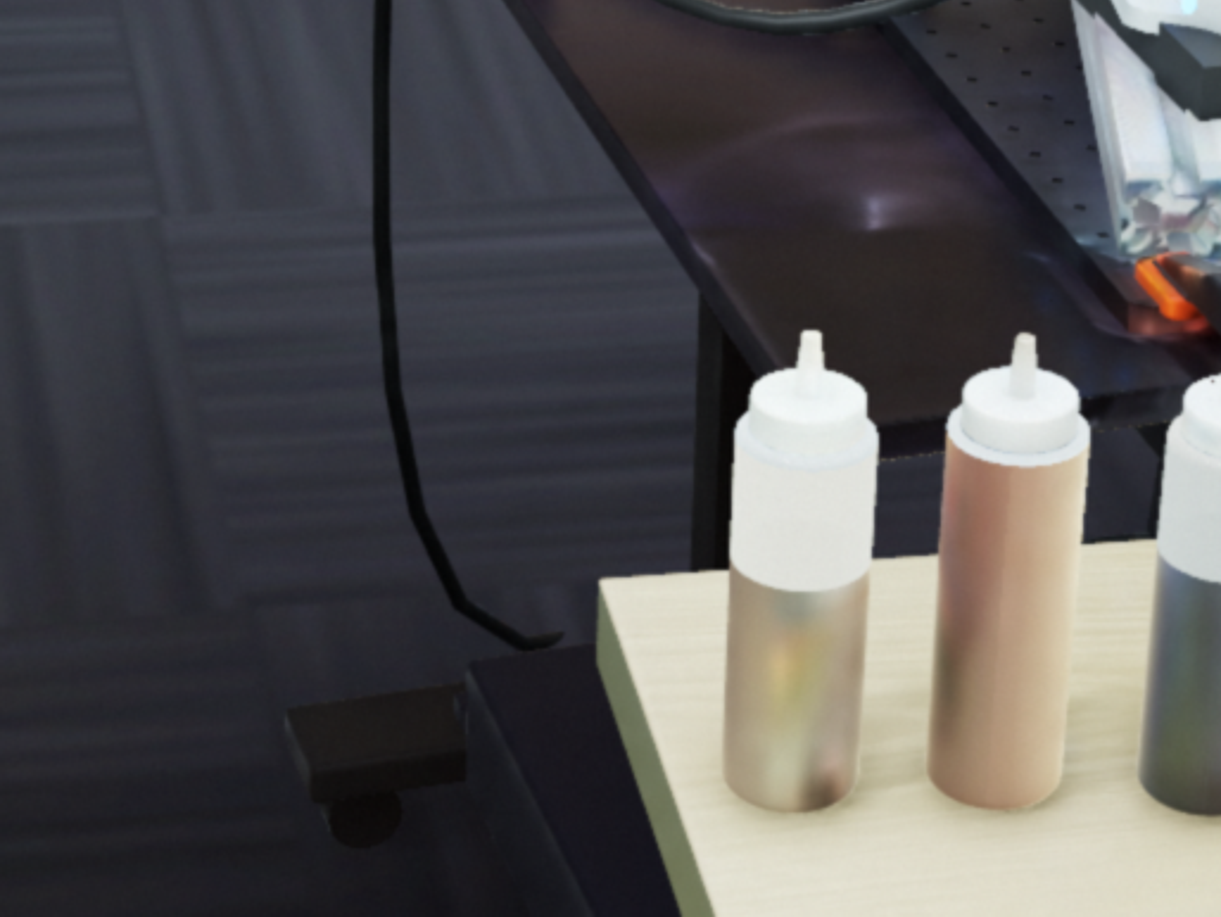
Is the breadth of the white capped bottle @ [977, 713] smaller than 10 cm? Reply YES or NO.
YES.
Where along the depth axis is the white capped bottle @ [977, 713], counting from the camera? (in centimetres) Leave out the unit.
155
